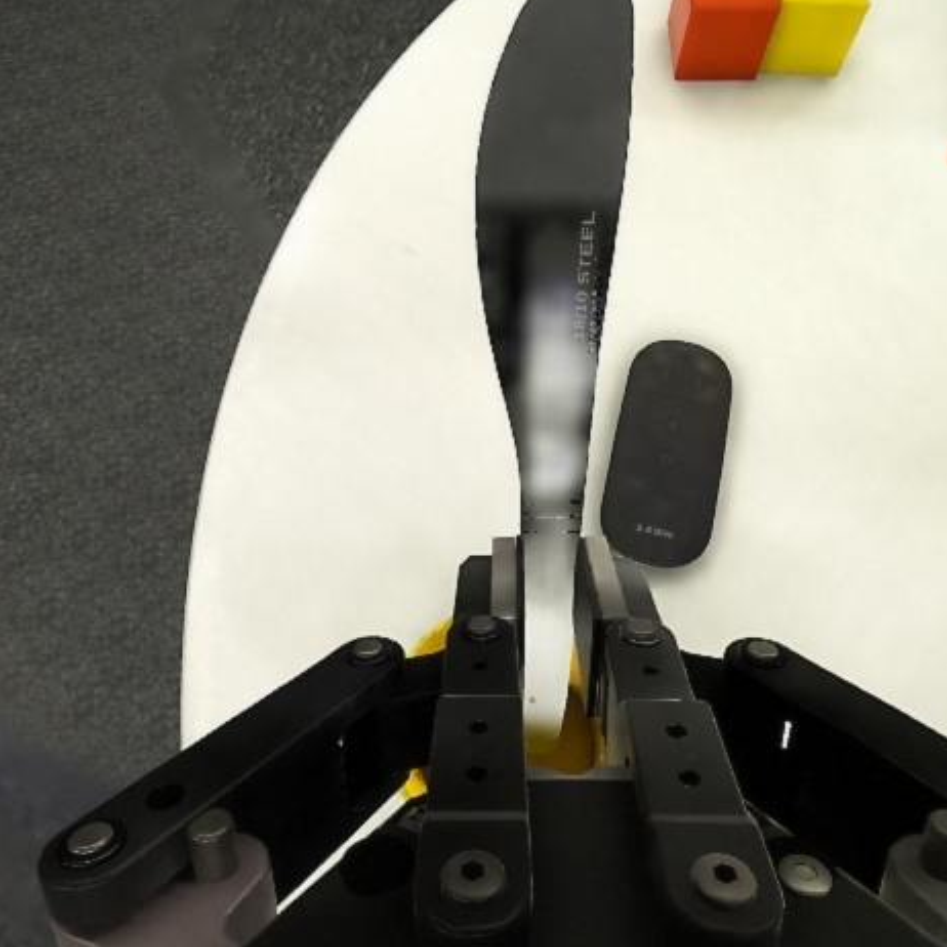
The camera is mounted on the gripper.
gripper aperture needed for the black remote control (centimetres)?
Looks like 5.4 cm.
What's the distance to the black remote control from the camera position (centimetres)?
Roughly 39.6 cm from the viewpoint.
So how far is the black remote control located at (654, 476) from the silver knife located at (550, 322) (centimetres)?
I get 27.0 cm.
